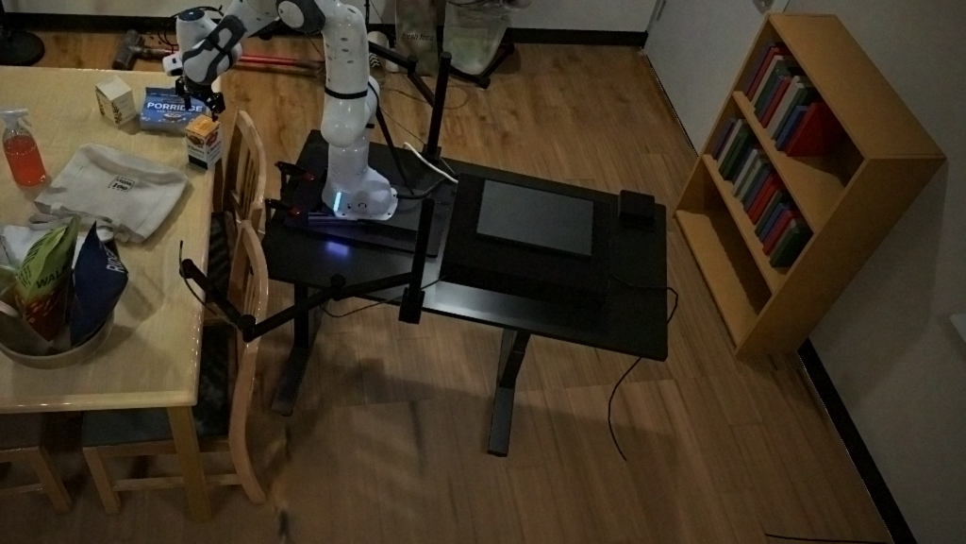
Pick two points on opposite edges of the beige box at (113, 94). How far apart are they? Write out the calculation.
Real size ≈ 15.0 cm
Opposite edges: (110, 77), (121, 125)
Apparent size = sqrt((121 - 110)^2 + (125 - 77)^2) = 49 px
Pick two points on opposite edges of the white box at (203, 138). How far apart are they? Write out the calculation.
Real size ≈ 17.5 cm
Opposite edges: (203, 114), (204, 171)
Apparent size = sqrt((204 - 203)^2 + (171 - 114)^2) = 57 px
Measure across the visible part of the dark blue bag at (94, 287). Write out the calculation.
Real size ≈ 11.6 cm
Opposite edges: (73, 281), (120, 296)
Apparent size = sqrt((120 - 73)^2 + (296 - 281)^2) = 49 px
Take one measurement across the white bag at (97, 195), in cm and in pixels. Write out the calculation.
Real size ≈ 34.4 cm
Opposite edges: (51, 183), (166, 215)
Apparent size = sqrt((166 - 51)^2 + (215 - 183)^2) = 119 px
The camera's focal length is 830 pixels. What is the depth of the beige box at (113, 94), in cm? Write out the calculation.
Depth = focal length * real size / apparent size = 830 * 15.0 / 49 = 254.1 cm
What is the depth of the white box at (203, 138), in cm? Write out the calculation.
Depth = focal length * real size / apparent size = 830 * 17.5 / 57 = 254.8 cm
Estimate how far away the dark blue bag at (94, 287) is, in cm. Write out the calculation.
Depth = focal length * real size / apparent size = 830 * 11.6 / 49 = 196.5 cm
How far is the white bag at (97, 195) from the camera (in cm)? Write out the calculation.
Depth = focal length * real size / apparent size = 830 * 34.4 / 119 = 239.9 cm
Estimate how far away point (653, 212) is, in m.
2.661
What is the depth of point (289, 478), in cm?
277.2
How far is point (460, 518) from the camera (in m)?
2.780
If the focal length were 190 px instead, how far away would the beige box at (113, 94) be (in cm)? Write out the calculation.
Depth = focal length * real size / apparent size = 190 * 15.0 / 49 = 58.2 cm
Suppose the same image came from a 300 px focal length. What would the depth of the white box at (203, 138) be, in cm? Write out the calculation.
Depth = focal length * real size / apparent size = 300 * 17.5 / 57 = 92.1 cm
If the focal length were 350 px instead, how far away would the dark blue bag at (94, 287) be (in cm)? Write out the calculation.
Depth = focal length * real size / apparent size = 350 * 11.6 / 49 = 82.9 cm
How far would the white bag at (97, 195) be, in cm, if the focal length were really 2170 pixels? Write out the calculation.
Depth = focal length * real size / apparent size = 2170 * 34.4 / 119 = 627.3 cm
